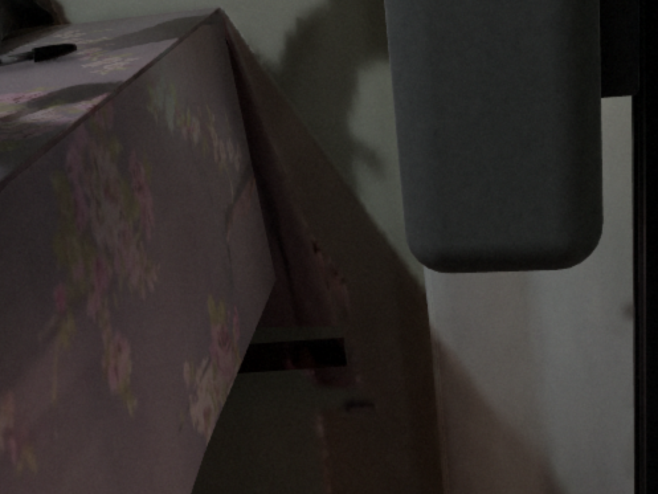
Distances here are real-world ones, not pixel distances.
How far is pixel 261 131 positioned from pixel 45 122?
553 mm

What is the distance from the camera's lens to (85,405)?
63.8 centimetres

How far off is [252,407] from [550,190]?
0.97 meters

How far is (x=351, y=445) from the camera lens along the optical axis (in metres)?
1.40

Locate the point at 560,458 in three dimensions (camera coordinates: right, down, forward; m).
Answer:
(0.293, 0.269, 1.327)

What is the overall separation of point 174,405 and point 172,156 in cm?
22.3

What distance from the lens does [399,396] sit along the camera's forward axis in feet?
4.49

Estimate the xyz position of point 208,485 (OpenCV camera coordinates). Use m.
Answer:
(-0.169, 0.333, 1.437)

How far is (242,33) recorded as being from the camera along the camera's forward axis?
121.4 centimetres

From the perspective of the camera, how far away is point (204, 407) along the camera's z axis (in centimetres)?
92.3

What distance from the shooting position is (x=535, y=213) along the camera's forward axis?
18.81 inches

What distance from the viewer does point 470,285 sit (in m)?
1.22

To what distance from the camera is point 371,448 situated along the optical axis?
1398 mm

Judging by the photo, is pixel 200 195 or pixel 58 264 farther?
pixel 200 195

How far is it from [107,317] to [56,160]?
0.12m

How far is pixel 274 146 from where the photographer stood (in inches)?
49.59

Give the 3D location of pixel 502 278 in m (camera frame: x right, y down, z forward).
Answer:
(0.204, 0.038, 1.239)

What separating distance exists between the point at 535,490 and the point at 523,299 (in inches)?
10.62

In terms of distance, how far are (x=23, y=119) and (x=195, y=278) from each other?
0.28m
